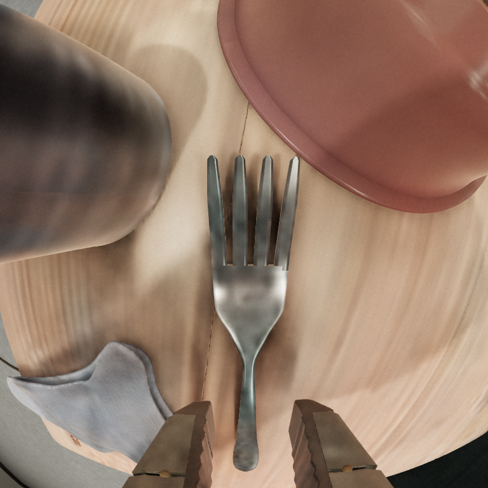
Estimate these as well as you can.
- What would it take, sideways and vertically, for the arm to point at the fork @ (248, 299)? Answer in m. Roughly is fine.
- left by 0.00 m / up by 0.05 m
- how far should the hand go to the side and up or down to be in front of the grey-blue cloth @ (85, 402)
Answer in m. Roughly is fine.
- left by 0.10 m / down by 0.03 m
- Could you tell me the side and height adjustment to line the gripper up with point (322, 251)? Answer in m. Roughly is fine.
- right by 0.03 m / up by 0.07 m
- lateral offset of point (333, 269) from the gripper fingers? Answer in m. Roughly is fine.
- right by 0.03 m
